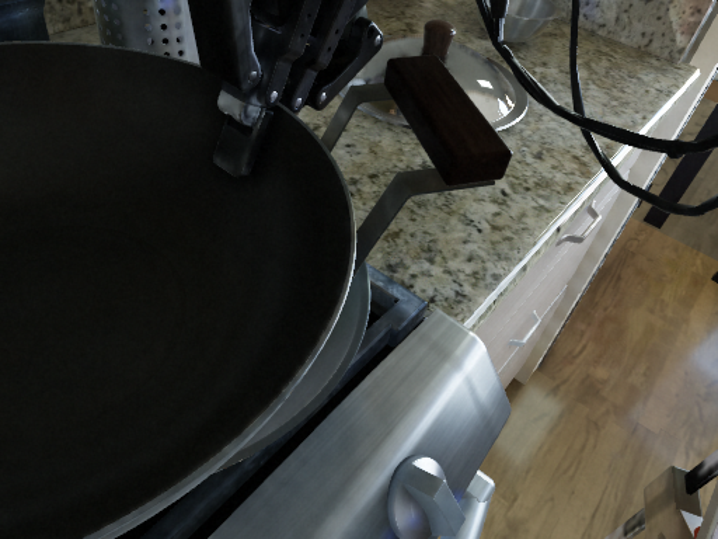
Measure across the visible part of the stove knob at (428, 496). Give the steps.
Actual size ≈ 3.9 cm
Opposite edges: (387, 496), (454, 496)
Size in pixels = 454 - 387 = 67 px
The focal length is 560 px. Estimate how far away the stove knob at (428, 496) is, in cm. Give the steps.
Depth = focal length · actual size / size in pixels = 560 · 3.9 / 67 = 32.6 cm
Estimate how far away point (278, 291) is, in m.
0.253
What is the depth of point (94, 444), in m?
0.209
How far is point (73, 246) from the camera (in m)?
0.280
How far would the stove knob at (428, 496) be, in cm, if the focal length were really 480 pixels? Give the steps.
Depth = focal length · actual size / size in pixels = 480 · 3.9 / 67 = 27.9 cm
